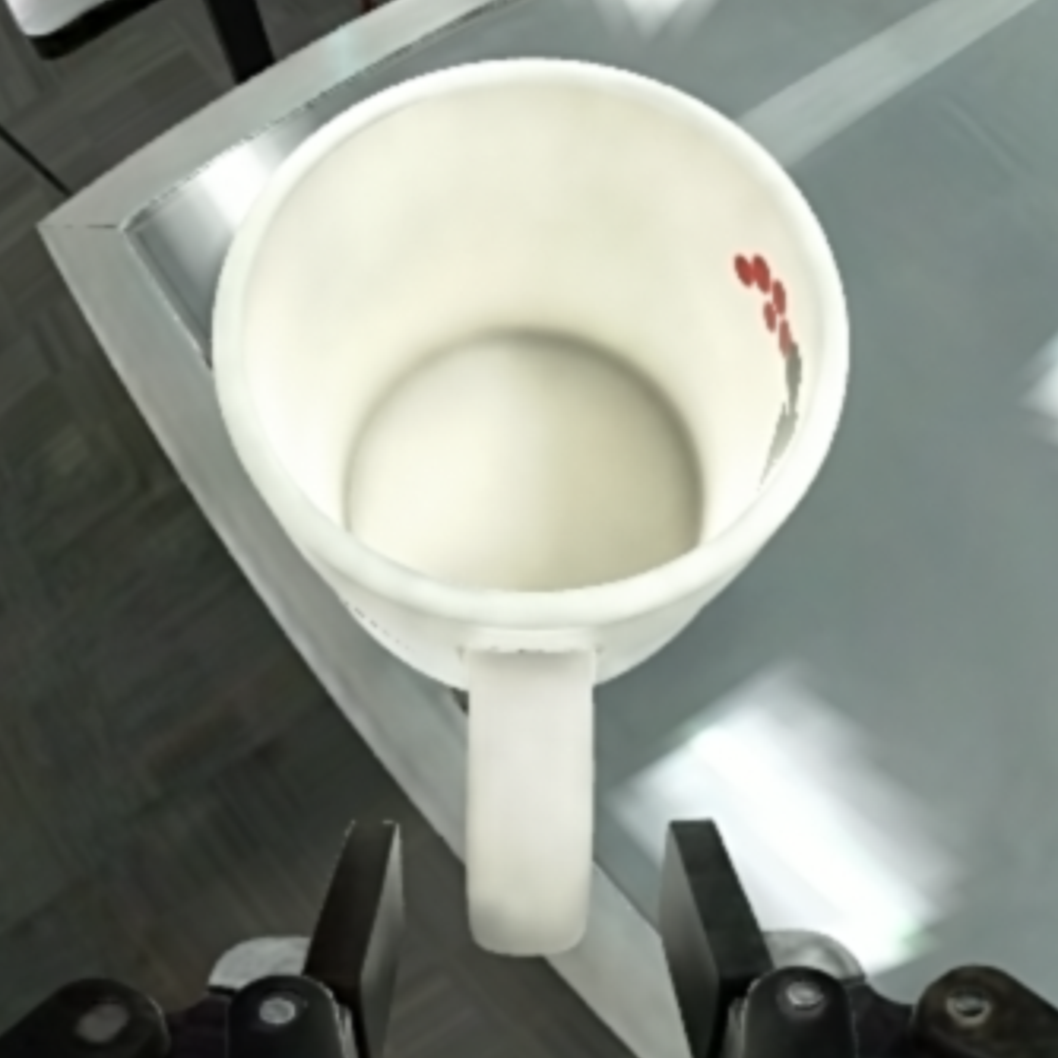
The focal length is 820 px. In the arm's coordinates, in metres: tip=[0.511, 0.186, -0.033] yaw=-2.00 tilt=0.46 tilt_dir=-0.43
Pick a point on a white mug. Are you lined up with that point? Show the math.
White mug: at (470, 362)
Spot straight below the gripper: (529, 851)
Offset right in the image ≈ -0.014 m
Offset up in the image ≈ 0.114 m
Image right, in the arm's axes = (cos(yaw), sin(yaw)) = (cos(-2.00), sin(-2.00)) = (-0.416, -0.909)
Image up, in the arm's axes = (-sin(yaw), cos(yaw)) = (0.909, -0.416)
Move = offset right × image right + offset up × image up = -0.014 × (-0.416, -0.909) + 0.114 × (0.909, -0.416) = (0.109, -0.035) m
New position = tip + move = (0.511, 0.186) + (0.109, -0.035) = (0.620, 0.151) m
Length of the move = √(0.109² + (-0.035)²) = 0.114 m
Lined up (within 0.02 m)? 0.114 ≥ 0.02, so no
